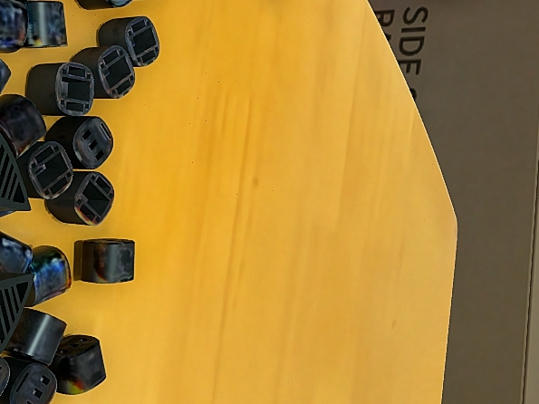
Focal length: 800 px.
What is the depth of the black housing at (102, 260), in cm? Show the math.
Actual size ≈ 1.6 cm
Opposite edges: (80, 260), (133, 260)
Size in the image = 133 - 80 = 53 px
Depth = focal length × actual size / size in the image = 800 × 1.6 / 53 = 24.2 cm
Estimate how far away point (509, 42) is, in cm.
148.8
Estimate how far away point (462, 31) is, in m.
1.53
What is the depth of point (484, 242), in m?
1.46
